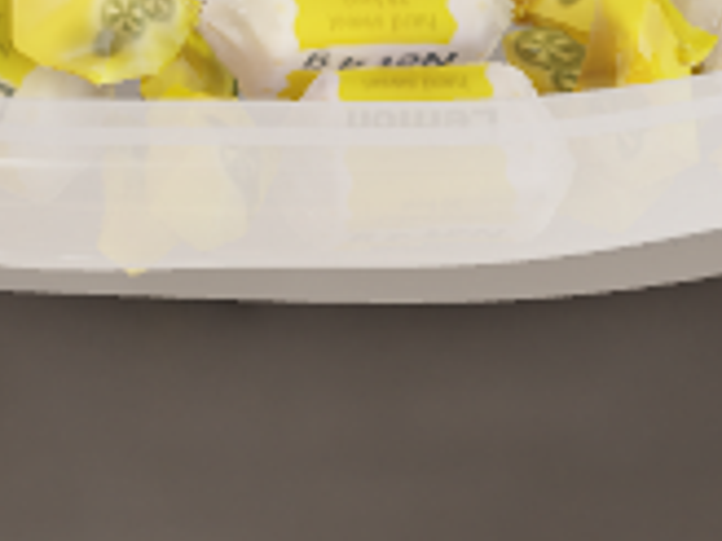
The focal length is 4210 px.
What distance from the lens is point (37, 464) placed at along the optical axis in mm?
355

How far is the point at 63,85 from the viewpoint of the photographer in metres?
0.357

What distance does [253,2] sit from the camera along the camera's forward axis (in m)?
0.356

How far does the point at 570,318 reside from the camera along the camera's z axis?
360mm

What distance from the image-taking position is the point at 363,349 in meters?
0.359
